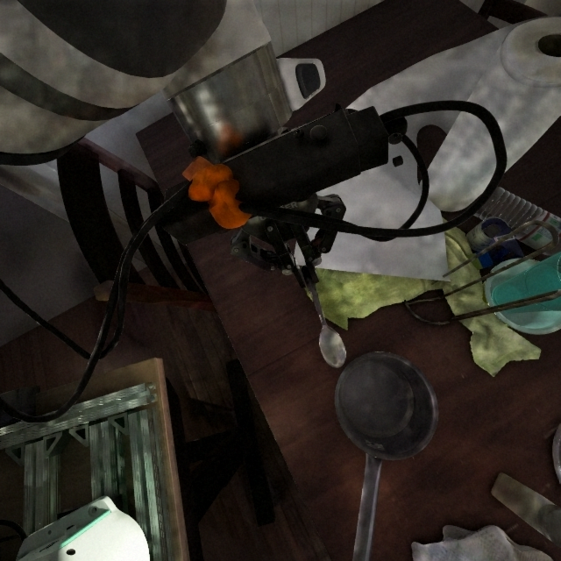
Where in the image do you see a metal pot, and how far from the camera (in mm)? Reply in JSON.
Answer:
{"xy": [375, 415], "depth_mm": 471}

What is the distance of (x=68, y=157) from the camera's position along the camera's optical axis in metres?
0.532

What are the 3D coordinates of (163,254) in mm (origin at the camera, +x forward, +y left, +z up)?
(1293, 576, 127)

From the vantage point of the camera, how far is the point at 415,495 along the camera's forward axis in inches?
17.26

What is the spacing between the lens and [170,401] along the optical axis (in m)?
0.551

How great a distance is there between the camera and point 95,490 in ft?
1.490

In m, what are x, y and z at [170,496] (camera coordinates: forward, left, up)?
(0.472, 0.198, -0.388)

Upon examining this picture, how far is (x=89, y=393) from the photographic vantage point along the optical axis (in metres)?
0.541

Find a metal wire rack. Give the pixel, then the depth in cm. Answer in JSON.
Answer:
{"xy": [553, 294], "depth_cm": 28.6}

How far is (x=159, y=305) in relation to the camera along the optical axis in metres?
1.425

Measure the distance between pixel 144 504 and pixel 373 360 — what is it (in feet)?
1.534

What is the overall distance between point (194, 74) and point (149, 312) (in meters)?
1.451

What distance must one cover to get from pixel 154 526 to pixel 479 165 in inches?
31.46

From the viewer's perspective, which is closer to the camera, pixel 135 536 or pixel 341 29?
pixel 135 536

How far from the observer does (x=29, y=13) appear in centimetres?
8.1

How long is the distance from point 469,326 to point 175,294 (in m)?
0.567

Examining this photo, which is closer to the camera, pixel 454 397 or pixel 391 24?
pixel 454 397

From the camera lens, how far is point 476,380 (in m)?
0.474

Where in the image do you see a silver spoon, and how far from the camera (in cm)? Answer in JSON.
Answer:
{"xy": [333, 353], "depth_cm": 33.8}

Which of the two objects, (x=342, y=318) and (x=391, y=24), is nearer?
(x=342, y=318)
